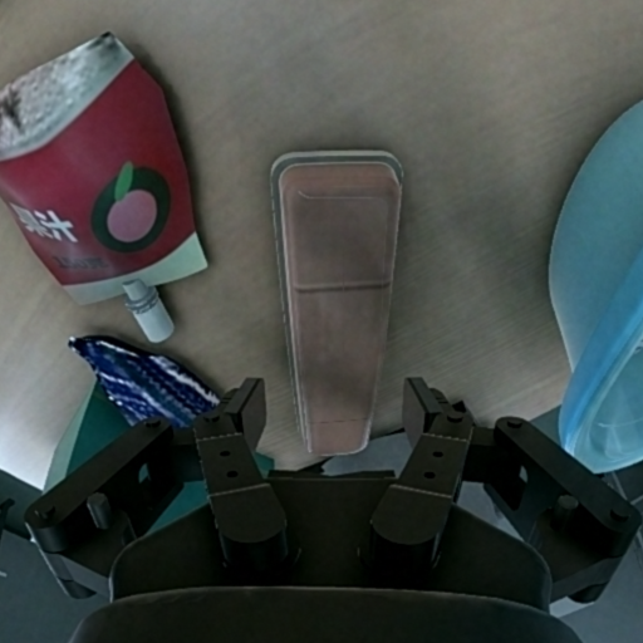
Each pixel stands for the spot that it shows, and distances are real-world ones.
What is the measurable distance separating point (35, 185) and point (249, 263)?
0.097 metres

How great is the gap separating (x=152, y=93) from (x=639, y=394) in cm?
31.1

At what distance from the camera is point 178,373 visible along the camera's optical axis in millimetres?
189

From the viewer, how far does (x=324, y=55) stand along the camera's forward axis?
10.6 cm

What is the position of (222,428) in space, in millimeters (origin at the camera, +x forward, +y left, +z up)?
(103, 29, -31)

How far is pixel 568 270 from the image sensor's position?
138mm

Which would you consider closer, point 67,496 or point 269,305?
point 67,496

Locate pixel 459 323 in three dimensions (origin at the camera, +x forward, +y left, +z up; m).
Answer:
(0.197, -0.077, -0.001)

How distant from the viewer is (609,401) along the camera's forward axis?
17.8cm

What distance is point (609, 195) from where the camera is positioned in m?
0.106

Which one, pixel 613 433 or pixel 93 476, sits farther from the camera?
pixel 613 433

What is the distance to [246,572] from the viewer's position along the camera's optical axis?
51mm

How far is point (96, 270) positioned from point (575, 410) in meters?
0.196

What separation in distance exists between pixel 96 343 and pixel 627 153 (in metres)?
0.256

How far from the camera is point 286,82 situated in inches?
4.38

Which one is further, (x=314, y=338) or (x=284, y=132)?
(x=314, y=338)

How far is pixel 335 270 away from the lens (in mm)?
136
